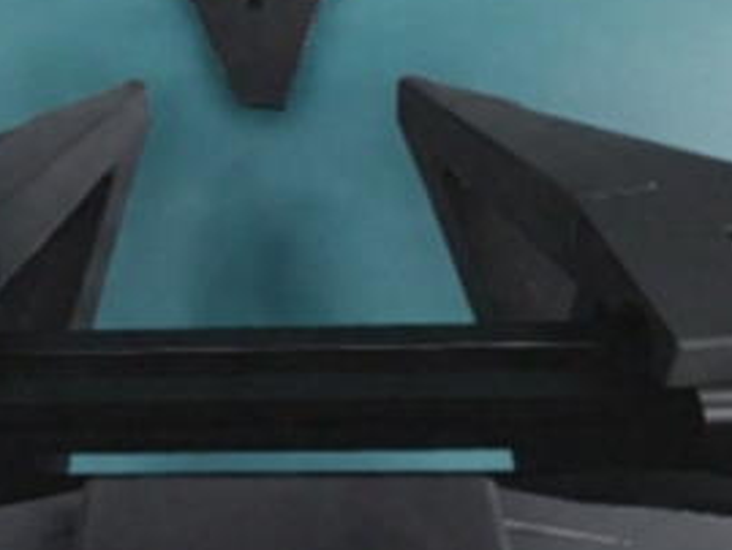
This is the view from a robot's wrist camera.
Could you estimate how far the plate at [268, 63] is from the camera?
The plate at [268, 63] lies at roughly 18.9cm from the camera.
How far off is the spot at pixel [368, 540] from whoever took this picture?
The estimated depth of the spot at pixel [368, 540] from the camera is 5.5cm.
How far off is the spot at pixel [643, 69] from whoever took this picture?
The spot at pixel [643, 69] appears at a camera distance of 19.9cm.
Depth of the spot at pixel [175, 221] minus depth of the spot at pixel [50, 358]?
With the spot at pixel [50, 358] set to zero depth, the spot at pixel [175, 221] sits at 9.7cm.
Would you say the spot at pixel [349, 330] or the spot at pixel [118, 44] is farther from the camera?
Between the spot at pixel [118, 44] and the spot at pixel [349, 330], the one that lies farther from the camera is the spot at pixel [118, 44].
